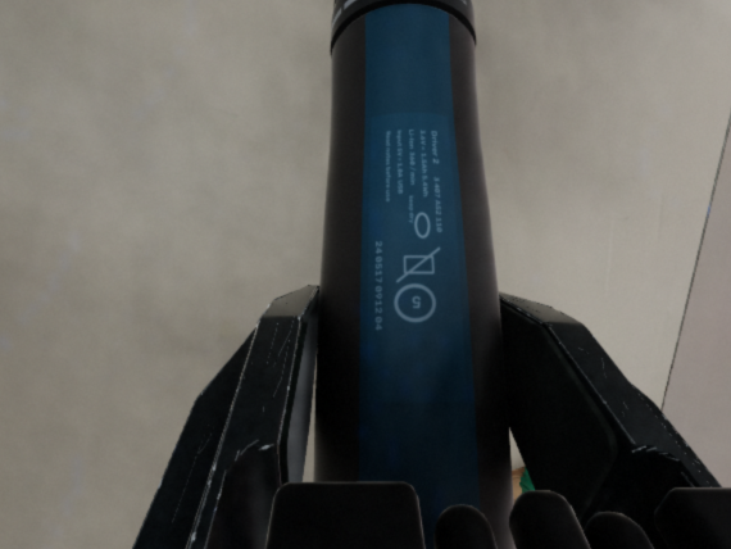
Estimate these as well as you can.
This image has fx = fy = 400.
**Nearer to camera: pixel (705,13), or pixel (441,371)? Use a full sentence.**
Between pixel (705,13) and pixel (441,371), the one closer to the camera is pixel (441,371).

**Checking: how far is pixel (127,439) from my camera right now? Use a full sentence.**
The depth of pixel (127,439) is 7 inches.

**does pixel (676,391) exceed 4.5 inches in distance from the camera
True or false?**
True

